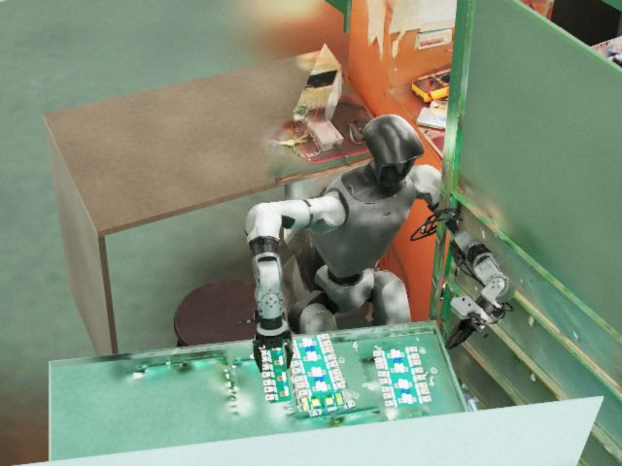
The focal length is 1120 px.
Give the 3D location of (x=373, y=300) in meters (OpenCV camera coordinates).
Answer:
(0.165, 0.178, 2.956)

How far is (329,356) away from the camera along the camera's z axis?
252.3cm

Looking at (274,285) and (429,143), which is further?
(429,143)

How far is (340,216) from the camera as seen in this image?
2.540m

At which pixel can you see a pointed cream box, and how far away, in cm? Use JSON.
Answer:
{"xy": [324, 105], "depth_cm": 331.3}

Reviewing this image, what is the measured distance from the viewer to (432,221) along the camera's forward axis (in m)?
2.646

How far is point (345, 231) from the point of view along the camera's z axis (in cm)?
260.4

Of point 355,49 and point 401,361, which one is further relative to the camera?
point 355,49

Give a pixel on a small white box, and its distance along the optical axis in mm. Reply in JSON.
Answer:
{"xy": [328, 138], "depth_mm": 3307}

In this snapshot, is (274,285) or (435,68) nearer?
(274,285)

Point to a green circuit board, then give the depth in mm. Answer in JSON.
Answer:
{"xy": [334, 398], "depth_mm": 2451}

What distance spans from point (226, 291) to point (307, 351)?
2.550ft

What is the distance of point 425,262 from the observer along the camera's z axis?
337.9cm

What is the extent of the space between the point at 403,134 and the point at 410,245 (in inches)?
41.08

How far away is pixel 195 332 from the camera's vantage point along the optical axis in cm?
314.5

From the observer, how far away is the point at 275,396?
2.395 metres

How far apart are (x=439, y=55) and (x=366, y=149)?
0.366 meters

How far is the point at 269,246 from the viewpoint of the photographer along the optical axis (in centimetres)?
237.0

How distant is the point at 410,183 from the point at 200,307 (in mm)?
865

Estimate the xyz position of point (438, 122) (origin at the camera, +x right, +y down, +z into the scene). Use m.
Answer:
(0.368, -0.317, 3.229)
